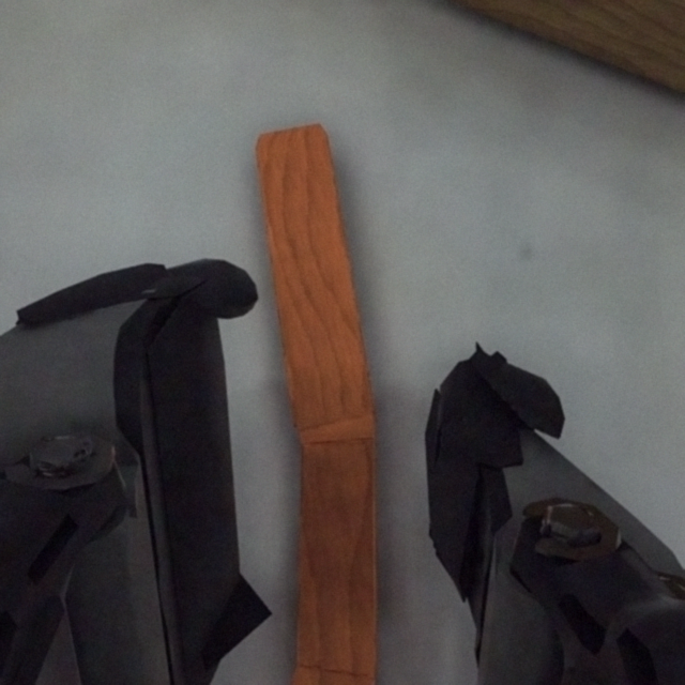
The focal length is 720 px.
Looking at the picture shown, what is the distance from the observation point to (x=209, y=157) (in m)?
0.160

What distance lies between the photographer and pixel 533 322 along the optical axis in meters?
0.143

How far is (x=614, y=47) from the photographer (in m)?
0.152

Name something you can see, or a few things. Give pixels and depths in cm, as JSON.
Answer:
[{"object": "curved orange beam", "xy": [310, 319], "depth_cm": 13.6}]

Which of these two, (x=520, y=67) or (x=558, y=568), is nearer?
(x=558, y=568)

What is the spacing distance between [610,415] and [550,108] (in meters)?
0.068

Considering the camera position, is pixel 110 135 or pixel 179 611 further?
pixel 110 135

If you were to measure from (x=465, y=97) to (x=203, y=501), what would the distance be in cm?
10.9

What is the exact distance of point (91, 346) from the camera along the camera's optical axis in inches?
2.85

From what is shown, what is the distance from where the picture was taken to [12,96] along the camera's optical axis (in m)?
0.169

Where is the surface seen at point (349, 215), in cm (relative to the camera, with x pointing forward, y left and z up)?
(15.3, -0.1, 2.7)

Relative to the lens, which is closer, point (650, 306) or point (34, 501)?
point (34, 501)

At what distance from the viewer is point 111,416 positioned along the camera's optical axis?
7.0 cm

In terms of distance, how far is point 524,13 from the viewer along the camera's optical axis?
0.513ft

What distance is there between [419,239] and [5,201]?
9.2 cm

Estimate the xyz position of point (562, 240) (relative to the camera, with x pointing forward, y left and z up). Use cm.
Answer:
(14.8, -4.5, 2.1)

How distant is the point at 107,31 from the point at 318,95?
55mm

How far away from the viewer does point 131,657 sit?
0.225 ft
